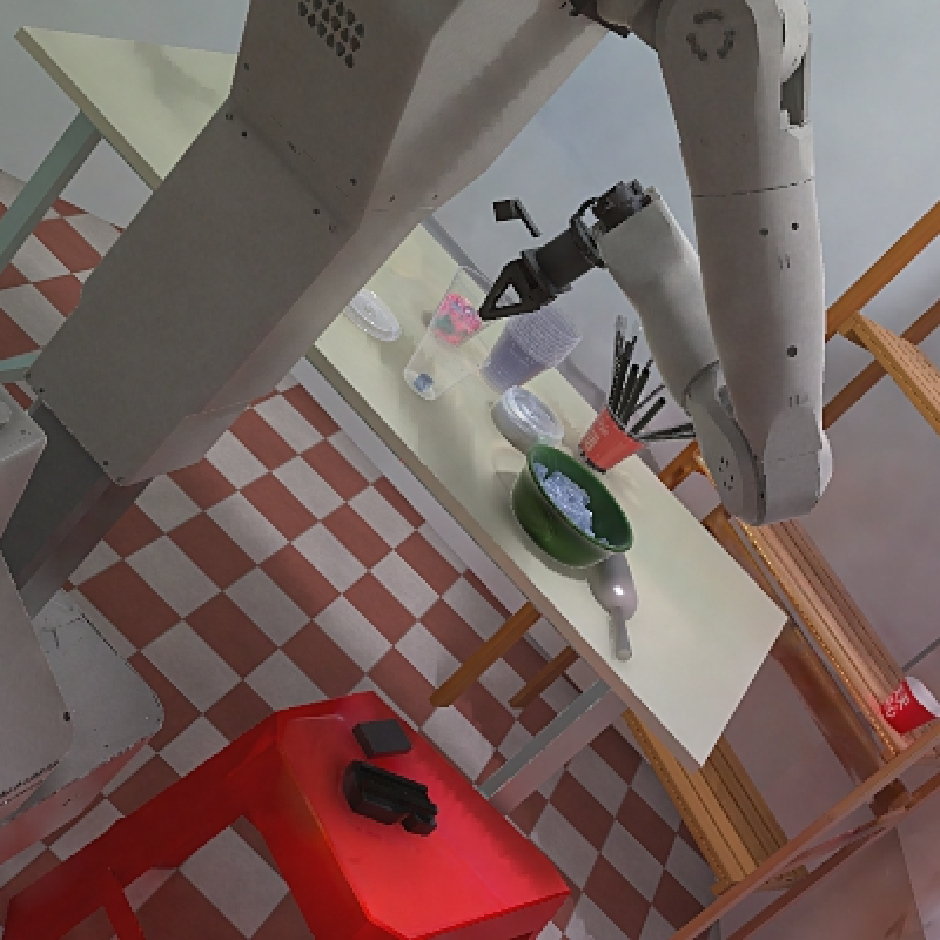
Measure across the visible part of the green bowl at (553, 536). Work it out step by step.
Physical span ≈ 15.1 cm
Opposite edges: (522, 467), (610, 555)
Apparent span = √((610 - 522)² + (555 - 467)²) = 124 px
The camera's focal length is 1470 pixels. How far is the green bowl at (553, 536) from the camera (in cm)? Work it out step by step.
Distance = focal length · physical span / apparent span = 1470 · 15.1 / 124 = 179.0 cm
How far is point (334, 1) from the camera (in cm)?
123.3
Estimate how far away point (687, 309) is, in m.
1.579
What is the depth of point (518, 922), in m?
1.784
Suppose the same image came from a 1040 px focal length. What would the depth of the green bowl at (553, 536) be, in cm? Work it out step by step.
Distance = focal length · physical span / apparent span = 1040 · 15.1 / 124 = 126.6 cm
